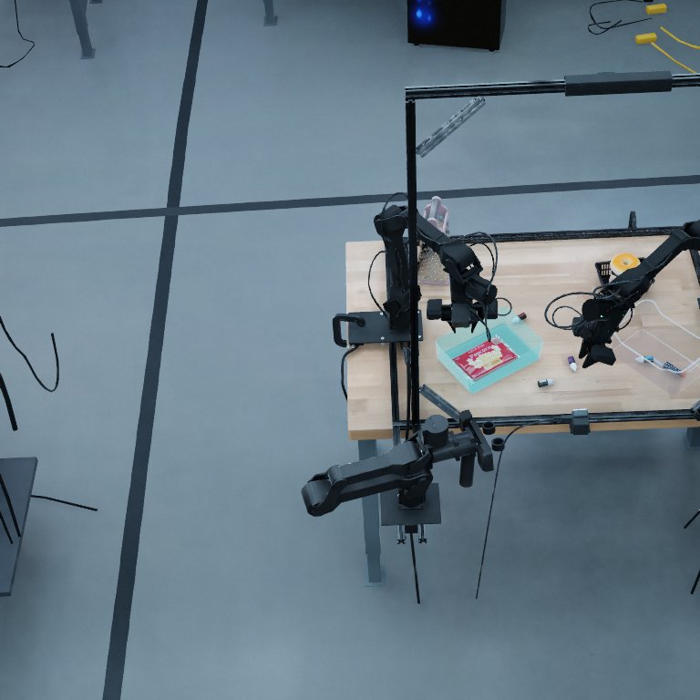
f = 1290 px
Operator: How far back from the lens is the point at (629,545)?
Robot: About 4.21 metres
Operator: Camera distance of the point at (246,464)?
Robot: About 4.53 metres
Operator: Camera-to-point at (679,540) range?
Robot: About 4.22 metres
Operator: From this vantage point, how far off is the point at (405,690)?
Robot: About 3.89 metres
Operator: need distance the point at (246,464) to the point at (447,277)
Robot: About 1.14 metres
